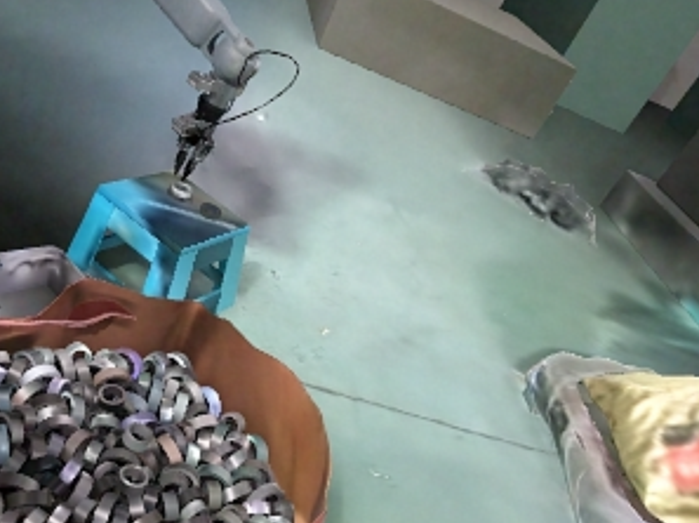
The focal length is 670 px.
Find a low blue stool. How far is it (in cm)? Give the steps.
Position in the image: (140, 215)
Edges: (87, 208), (242, 260)
Span in the image = sqrt((242 - 87)**2 + (260 - 208)**2) = 163 px
True span ~ 39.6 cm
Distance = focal length * true span / span in the image = 670 * 39.6 / 163 = 162.8 cm
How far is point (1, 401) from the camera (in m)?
0.822
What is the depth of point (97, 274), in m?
1.635
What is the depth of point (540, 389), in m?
1.966
